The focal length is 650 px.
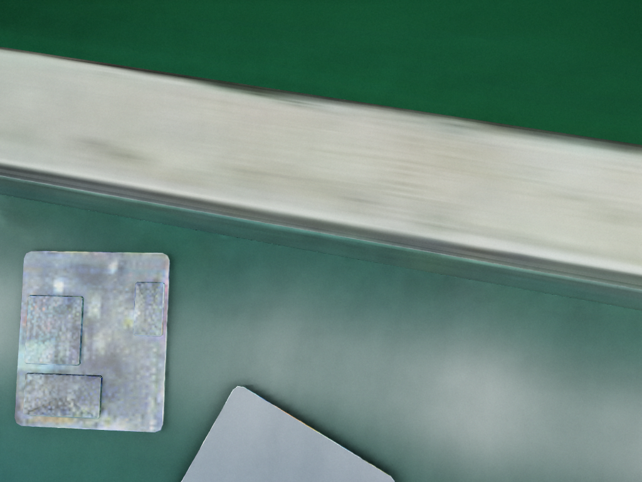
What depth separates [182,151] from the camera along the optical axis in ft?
0.797

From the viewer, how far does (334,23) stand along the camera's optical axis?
0.251m

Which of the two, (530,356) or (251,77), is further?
(251,77)

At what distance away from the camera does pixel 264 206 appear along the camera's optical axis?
23.8cm

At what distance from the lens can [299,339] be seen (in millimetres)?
238

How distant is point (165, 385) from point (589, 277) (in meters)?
0.156

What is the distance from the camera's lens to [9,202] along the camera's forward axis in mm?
255

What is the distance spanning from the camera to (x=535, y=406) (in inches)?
8.92

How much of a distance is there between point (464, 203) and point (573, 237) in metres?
0.039

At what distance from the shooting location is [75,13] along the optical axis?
26.4 centimetres

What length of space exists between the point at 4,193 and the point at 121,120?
0.184 feet

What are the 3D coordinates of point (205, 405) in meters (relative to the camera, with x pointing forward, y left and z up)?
(0.240, 0.042, -0.060)

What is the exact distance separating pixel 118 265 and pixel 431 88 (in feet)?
0.443

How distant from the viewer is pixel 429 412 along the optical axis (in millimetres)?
230

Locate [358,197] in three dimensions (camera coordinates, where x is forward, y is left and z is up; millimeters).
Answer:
(234, -14, 16)

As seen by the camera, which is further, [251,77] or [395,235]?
[251,77]

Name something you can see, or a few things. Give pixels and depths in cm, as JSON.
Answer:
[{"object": "circuit board", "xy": [120, 375], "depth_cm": 24.2}, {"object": "pale rail", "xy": [489, 219], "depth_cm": 22.8}]
